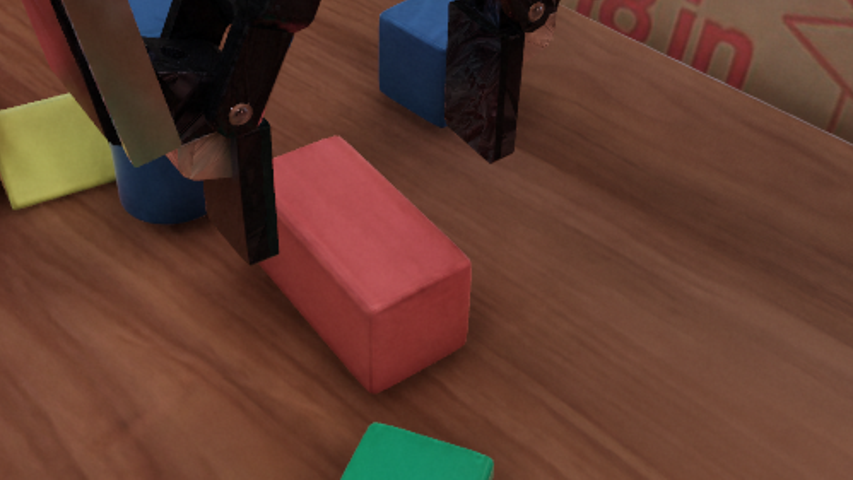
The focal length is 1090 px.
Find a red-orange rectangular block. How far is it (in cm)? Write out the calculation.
Pixel: (339, 214)
Opposite edges: (299, 310), (418, 209)
Size in pixels = sqrt((418 - 299)^2 + (310 - 209)^2) = 156 px
Physical size ≈ 4.0 cm
Depth = focal length * physical size / size in pixels = 1090 * 4.0 / 156 = 27.9 cm
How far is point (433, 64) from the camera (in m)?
0.331
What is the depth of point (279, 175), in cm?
27.4
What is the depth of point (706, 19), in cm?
39.9
